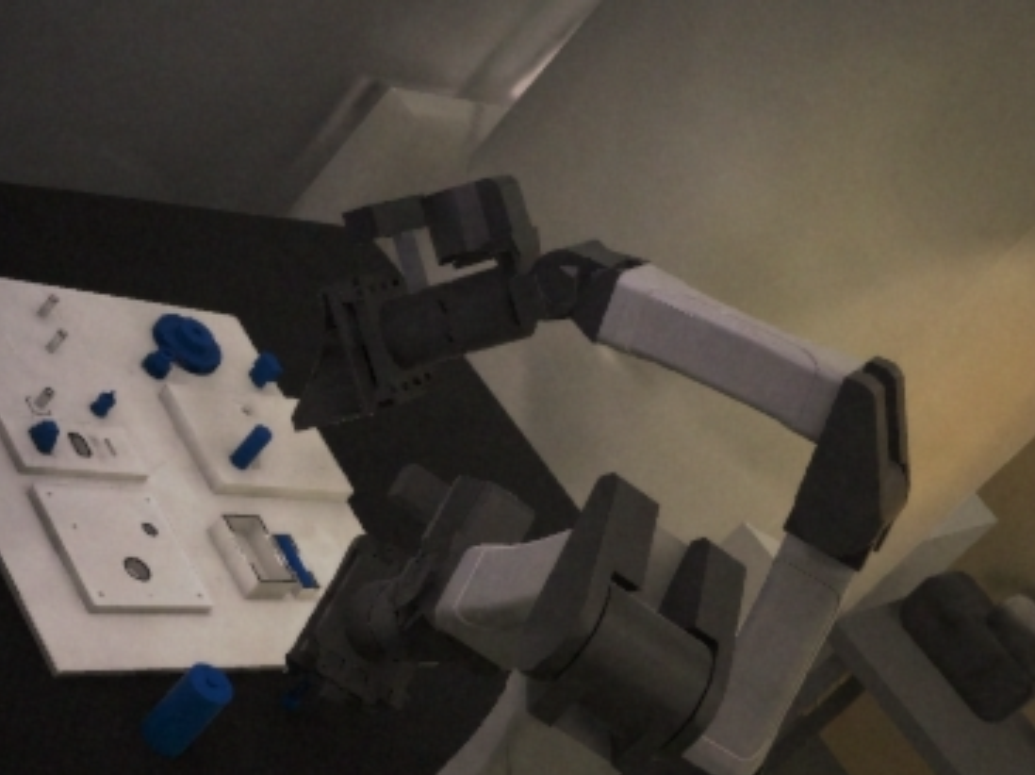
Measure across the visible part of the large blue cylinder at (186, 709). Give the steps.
Actual size ≈ 6.5 cm
Opposite edges: (153, 746), (220, 673)
Size in the image = √((220 − 153)² + (746 − 673)²) = 99 px
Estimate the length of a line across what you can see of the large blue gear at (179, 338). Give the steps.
Actual size ≈ 6.2 cm
Opposite edges: (155, 324), (220, 363)
Size in the image = √((220 − 155)² + (363 − 324)²) = 76 px
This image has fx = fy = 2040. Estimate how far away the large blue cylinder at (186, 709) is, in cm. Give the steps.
Distance = focal length × actual size ÷ size in the image = 2040 × 6.5 ÷ 99 = 133.9 cm
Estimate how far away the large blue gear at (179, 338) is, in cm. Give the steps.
Distance = focal length × actual size ÷ size in the image = 2040 × 6.2 ÷ 76 = 166.4 cm
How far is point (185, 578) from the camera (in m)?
1.466
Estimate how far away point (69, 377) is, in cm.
156.1
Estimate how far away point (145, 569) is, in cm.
144.3
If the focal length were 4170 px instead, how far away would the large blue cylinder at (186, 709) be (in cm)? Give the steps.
Distance = focal length × actual size ÷ size in the image = 4170 × 6.5 ÷ 99 = 273.8 cm
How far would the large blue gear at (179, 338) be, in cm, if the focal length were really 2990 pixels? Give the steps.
Distance = focal length × actual size ÷ size in the image = 2990 × 6.2 ÷ 76 = 243.9 cm
